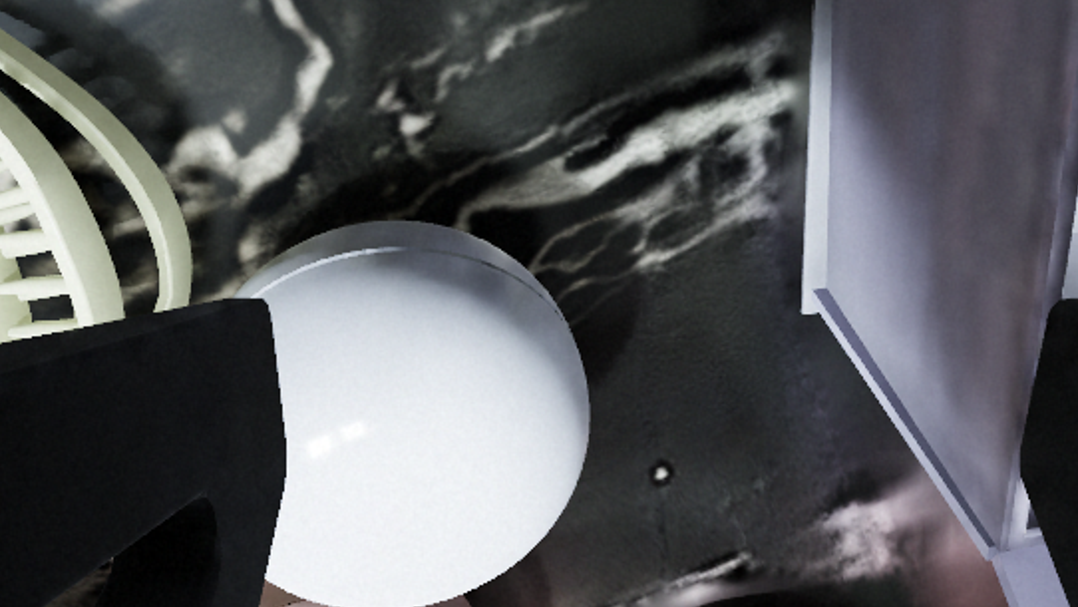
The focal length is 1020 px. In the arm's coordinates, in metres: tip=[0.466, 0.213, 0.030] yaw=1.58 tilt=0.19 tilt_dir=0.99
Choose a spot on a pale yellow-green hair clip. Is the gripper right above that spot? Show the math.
Pale yellow-green hair clip: at (76, 229)
Spot straight below the gripper: (520, 45)
Offset right in the picture: about -0.053 m
Offset up in the picture: about -0.011 m
Picture right, in the arm's axes = (cos(yaw), sin(yaw)) = (cos(1.58), sin(1.58)) = (-0.009, 1.000)
Picture up, in the arm's axes = (-sin(yaw), cos(yaw)) = (-1.000, -0.009)
Move = offset right * picture right + offset up * picture up = -0.053 * (-0.009, 1.000) + (-0.011) * (-1.000, -0.009) = (0.011, -0.053) m
Goal = tip + move = (0.466, 0.213) + (0.011, -0.053) = (0.477, 0.160) m
Length of the move = sqrt(0.011^2 + (-0.053)^2) = 0.054 m
Lined up (within 0.02 m)? 0.054 >= 0.02, so no
